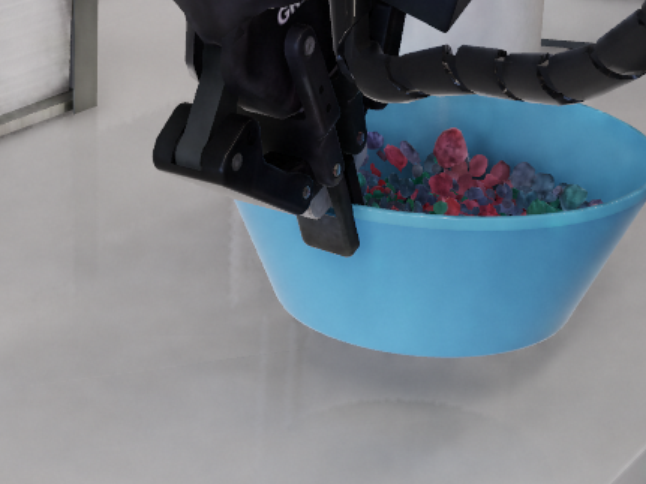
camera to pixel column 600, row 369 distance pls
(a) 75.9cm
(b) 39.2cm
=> a
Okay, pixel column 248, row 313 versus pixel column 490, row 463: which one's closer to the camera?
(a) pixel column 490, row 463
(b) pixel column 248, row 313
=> a
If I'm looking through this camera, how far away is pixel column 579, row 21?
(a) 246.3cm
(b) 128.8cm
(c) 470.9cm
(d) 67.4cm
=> b
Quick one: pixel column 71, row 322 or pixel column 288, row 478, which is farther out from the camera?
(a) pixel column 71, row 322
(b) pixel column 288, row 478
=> a
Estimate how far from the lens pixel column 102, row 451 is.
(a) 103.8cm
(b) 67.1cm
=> b
